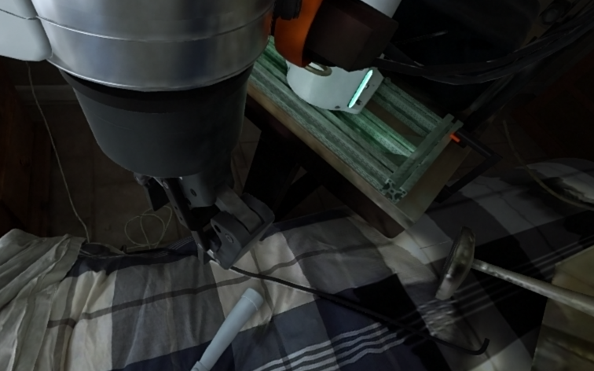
If I'm looking through this camera, how far away is the wooden furniture at (x=13, y=161)?
(1) 83.5 cm
(2) 33.5 cm
(3) 52.8 cm
(4) 131.9 cm
-> 1
Give me the direct distance from the point at (x=361, y=98) to the wooden furniture at (x=13, y=161).
(1) 101.1 cm
(2) 62.5 cm
(3) 38.7 cm
-> 1
Which is nearer to us in this shot, the point at (x=437, y=9) or the point at (x=258, y=207)?
(1) the point at (x=437, y=9)
(2) the point at (x=258, y=207)
-> 2
From where the camera sits, does the point at (x=76, y=130) lie nearer than the point at (x=111, y=85)?
(1) No
(2) Yes
-> 1
Which is more close to camera, the point at (x=577, y=263) or the point at (x=219, y=181)?
(1) the point at (x=577, y=263)
(2) the point at (x=219, y=181)
-> 2
The point at (x=219, y=181) is how far from the point at (x=437, y=9)?
(1) 71.4 cm
(2) 236.2 cm
(3) 429.5 cm
(4) 129.8 cm
-> 1
how far is the point at (x=258, y=207) from the point at (x=76, y=130) in real life
(1) 87.7 cm
(2) 148.6 cm
(3) 252.0 cm
(4) 51.7 cm
-> 2
